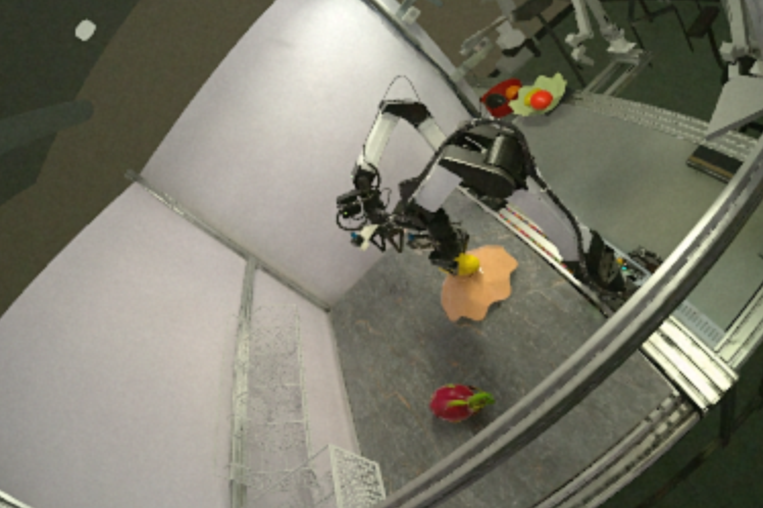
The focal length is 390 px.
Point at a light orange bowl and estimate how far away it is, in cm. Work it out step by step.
Pixel: (455, 298)
Opposite edges: (446, 315), (507, 254)
Size in the image = sqrt((507 - 446)^2 + (315 - 254)^2) = 86 px
True size ≈ 23.4 cm
Distance from the camera = focal length * true size / size in the image = 390 * 23.4 / 86 = 106.1 cm
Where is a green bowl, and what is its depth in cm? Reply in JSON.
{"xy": [553, 86], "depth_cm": 121.1}
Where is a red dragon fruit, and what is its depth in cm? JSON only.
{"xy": [455, 400], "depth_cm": 79.1}
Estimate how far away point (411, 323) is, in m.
1.173
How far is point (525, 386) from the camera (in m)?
0.773
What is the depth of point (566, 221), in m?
0.597
